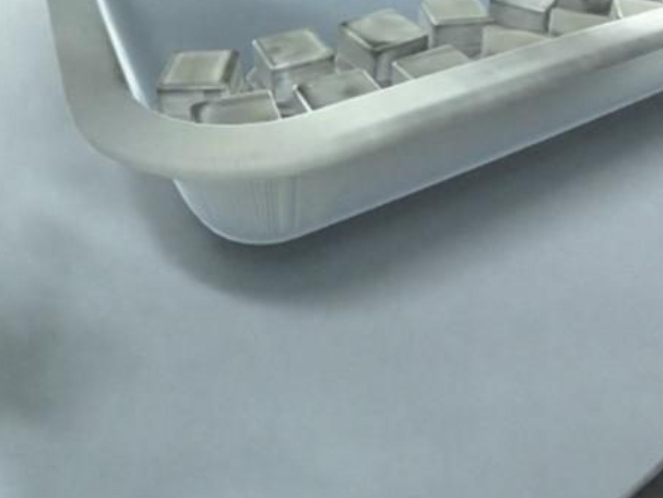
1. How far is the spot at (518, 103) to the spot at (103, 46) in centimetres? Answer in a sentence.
A string stretched from the spot at (518, 103) to the spot at (103, 46) would measure 9.5 cm.
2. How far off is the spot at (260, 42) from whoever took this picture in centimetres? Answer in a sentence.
Measured from the camera, the spot at (260, 42) is 16.0 cm away.
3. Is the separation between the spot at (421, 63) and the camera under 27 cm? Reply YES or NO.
YES
